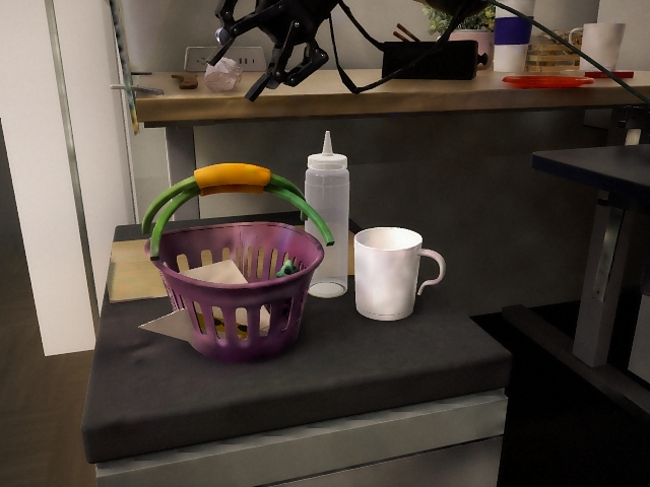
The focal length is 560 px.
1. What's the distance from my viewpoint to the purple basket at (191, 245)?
64.8 cm
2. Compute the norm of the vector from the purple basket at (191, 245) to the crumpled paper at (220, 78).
25.3 cm
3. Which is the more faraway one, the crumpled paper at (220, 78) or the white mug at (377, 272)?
the crumpled paper
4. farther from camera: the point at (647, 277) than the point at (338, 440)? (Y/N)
Y
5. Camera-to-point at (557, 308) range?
195.4 cm
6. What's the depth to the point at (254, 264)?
66.3 cm
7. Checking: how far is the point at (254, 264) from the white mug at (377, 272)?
15.8 cm
